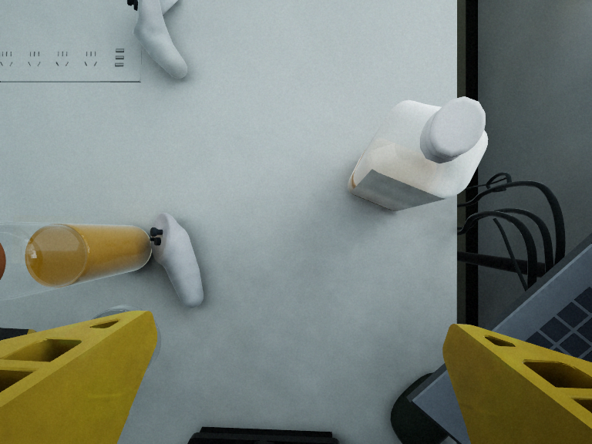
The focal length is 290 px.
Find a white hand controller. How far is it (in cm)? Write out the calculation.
Pixel: (186, 274)
Edges: (160, 213), (190, 308)
Apparent span = √((190 − 160)² + (308 − 213)²) = 100 px
True span ≈ 13.2 cm
Distance = focal length × true span / apparent span = 290 × 13.2 / 100 = 38.3 cm
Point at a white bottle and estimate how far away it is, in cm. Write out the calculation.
Pixel: (404, 147)
Edges: (378, 129), (472, 176)
Apparent span = √((472 − 378)² + (176 − 129)²) = 105 px
True span ≈ 8.2 cm
Distance = focal length × true span / apparent span = 290 × 8.2 / 105 = 22.6 cm
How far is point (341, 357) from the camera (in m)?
0.40
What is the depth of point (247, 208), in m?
0.41
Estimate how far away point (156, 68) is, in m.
0.42
